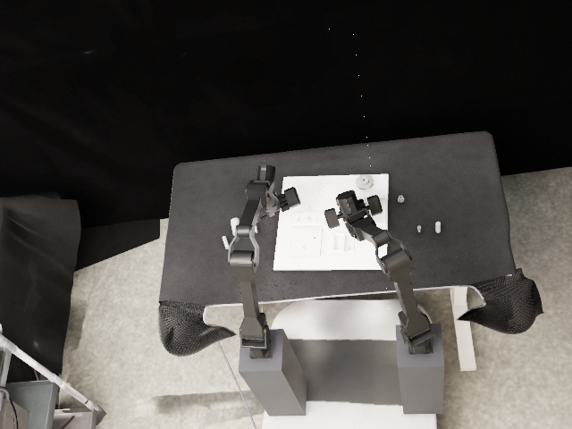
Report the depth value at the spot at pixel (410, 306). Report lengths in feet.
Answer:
6.5 ft
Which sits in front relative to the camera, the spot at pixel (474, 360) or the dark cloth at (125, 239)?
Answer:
the spot at pixel (474, 360)
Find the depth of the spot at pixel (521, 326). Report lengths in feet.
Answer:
7.3 ft
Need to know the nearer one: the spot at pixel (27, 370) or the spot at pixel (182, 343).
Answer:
the spot at pixel (182, 343)
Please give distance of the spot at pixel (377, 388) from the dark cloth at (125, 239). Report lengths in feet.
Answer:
5.2 ft
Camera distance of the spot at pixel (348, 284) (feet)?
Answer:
7.5 ft
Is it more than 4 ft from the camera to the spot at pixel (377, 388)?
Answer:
yes
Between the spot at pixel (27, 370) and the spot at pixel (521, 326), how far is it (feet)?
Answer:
6.3 ft
